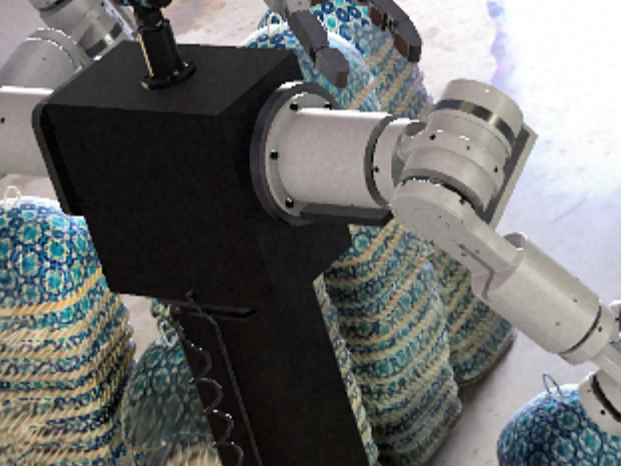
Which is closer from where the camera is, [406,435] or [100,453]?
[100,453]

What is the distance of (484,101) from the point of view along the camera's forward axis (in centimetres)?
358.5

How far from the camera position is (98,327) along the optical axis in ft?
14.831

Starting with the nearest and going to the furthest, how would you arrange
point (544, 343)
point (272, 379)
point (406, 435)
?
point (544, 343)
point (272, 379)
point (406, 435)

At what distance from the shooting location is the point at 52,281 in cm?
443.7

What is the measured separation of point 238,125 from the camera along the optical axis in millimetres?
3700

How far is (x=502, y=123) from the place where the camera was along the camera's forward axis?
3584 millimetres

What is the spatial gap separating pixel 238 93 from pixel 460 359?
1.460m

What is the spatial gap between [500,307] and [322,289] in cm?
110.9

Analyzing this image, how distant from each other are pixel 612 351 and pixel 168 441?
987mm

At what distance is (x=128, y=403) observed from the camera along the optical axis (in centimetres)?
448.7

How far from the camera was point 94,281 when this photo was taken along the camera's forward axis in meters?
4.506

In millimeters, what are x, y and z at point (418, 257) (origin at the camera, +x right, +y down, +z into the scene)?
(171, 38, 4857)

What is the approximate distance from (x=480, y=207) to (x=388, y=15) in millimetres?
763

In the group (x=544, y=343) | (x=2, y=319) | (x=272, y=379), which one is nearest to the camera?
(x=544, y=343)

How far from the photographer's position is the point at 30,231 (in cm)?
446.3

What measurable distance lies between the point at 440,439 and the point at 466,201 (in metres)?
1.458

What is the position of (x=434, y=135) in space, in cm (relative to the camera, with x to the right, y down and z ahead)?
(14.4, -11.4, 356.4)

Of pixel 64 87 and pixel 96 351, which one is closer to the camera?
pixel 64 87

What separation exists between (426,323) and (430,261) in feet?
0.533

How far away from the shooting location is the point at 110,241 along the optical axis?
153.92 inches

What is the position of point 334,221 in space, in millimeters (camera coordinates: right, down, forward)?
(29, -15, 3707)

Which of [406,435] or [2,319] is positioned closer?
[2,319]
